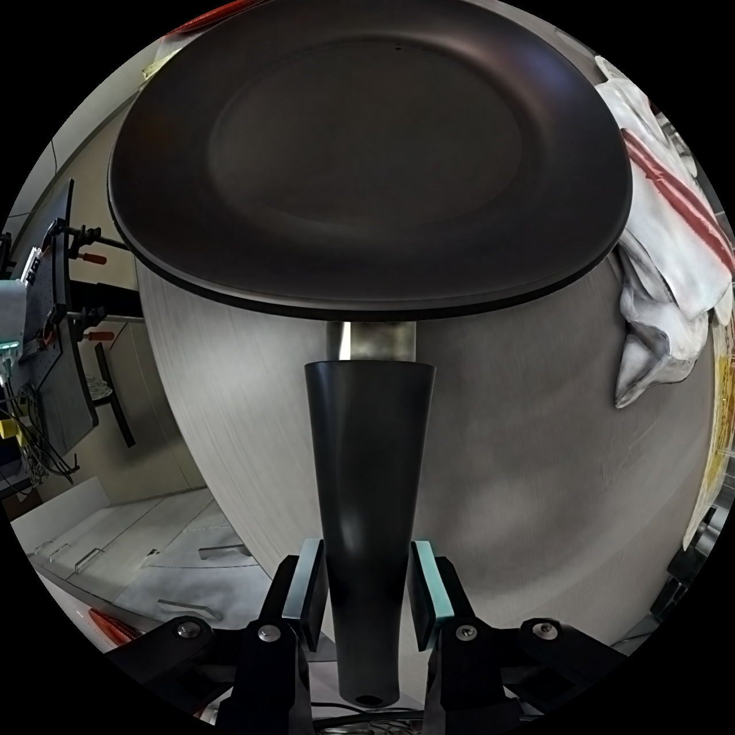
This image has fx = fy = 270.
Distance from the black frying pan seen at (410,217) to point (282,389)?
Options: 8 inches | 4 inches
4 inches
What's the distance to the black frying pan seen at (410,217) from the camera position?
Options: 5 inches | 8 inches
5 inches
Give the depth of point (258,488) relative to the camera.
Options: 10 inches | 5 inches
5 inches
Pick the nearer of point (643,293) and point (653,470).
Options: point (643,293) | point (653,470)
point (643,293)
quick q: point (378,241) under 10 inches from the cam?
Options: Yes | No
Yes
